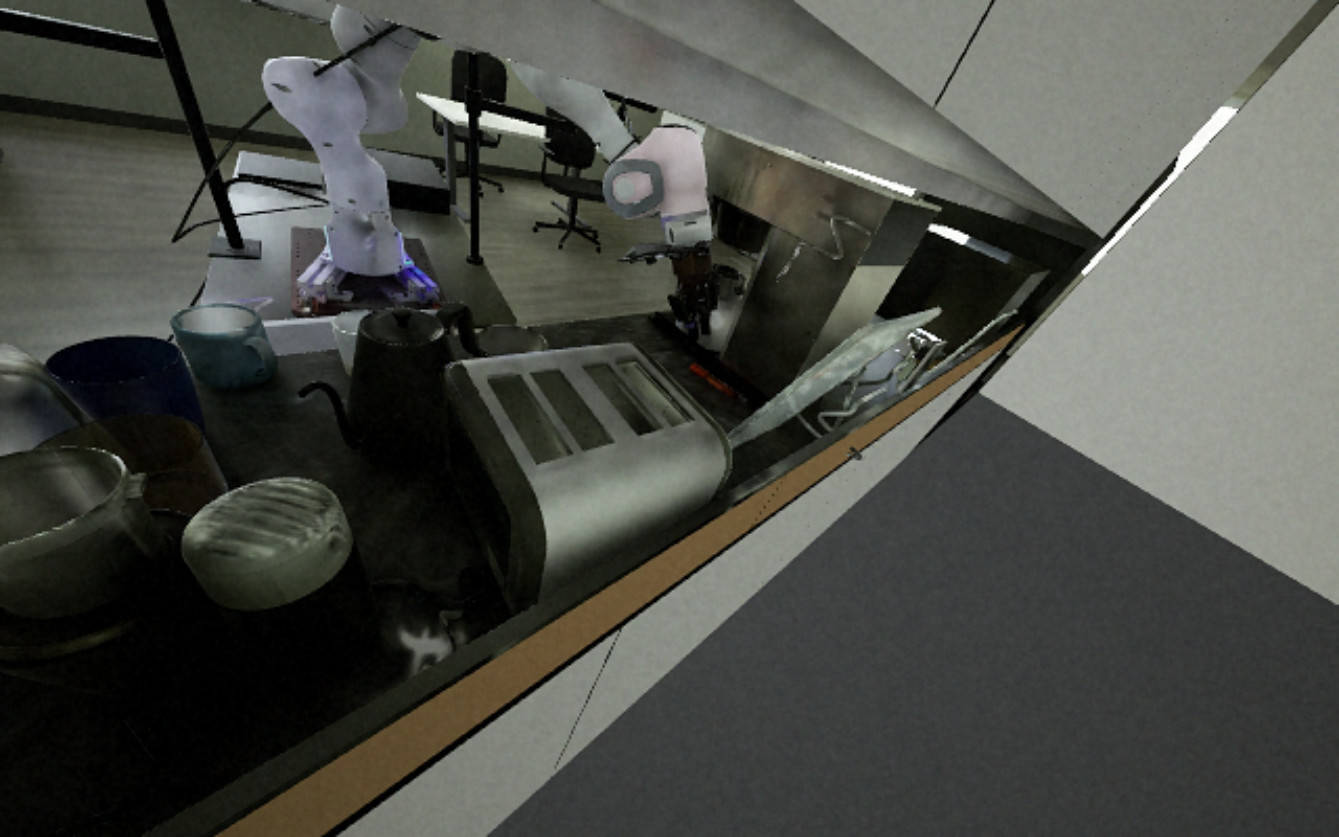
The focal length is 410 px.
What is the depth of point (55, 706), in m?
0.308
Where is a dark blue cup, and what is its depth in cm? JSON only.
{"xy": [132, 383], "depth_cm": 39.7}
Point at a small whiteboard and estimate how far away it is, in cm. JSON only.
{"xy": [752, 419], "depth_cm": 57.4}
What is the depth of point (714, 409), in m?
0.856
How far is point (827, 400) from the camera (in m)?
1.025
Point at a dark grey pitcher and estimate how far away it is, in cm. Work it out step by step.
Pixel: (392, 415)
Edge pixels: (347, 445), (472, 320)
Apparent span = √((472 − 347)² + (445 − 320)²) = 177 px
Physical span ≈ 23.8 cm
Distance = focal length × physical span / apparent span = 410 × 23.8 / 177 = 55.1 cm
